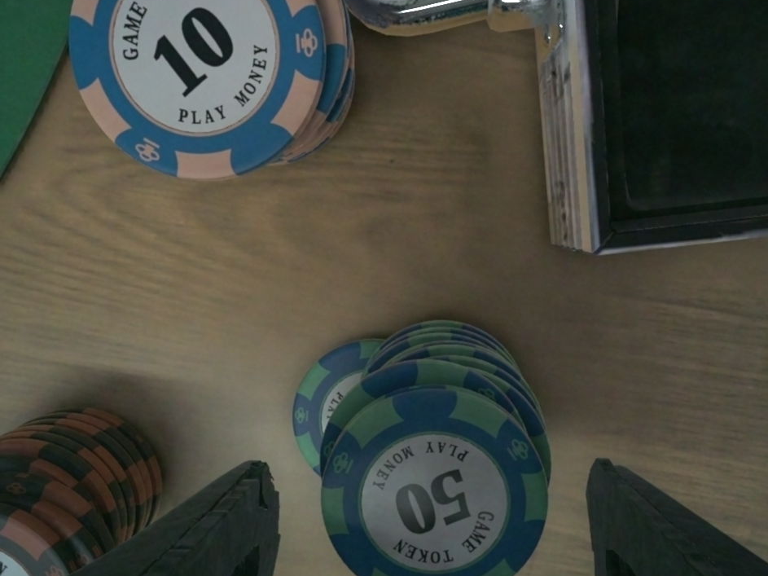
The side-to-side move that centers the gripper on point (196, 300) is 5.8 cm left.
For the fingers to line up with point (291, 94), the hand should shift 2.3 cm left.
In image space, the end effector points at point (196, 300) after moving up.
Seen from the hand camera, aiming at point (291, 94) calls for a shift up.
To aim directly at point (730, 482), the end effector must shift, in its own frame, down.
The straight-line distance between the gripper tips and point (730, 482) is 8.5 cm.
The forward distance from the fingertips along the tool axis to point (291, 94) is 1.4 cm.
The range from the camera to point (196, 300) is 12.7 cm.
